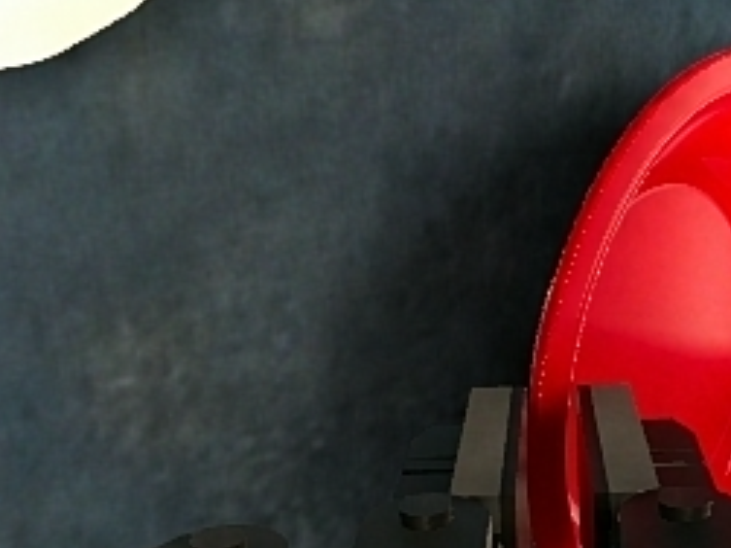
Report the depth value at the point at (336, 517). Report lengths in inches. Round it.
7 inches.
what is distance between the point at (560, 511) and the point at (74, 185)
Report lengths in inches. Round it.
3 inches.
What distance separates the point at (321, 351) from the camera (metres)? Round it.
0.18 metres.
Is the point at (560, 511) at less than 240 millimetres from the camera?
Yep.
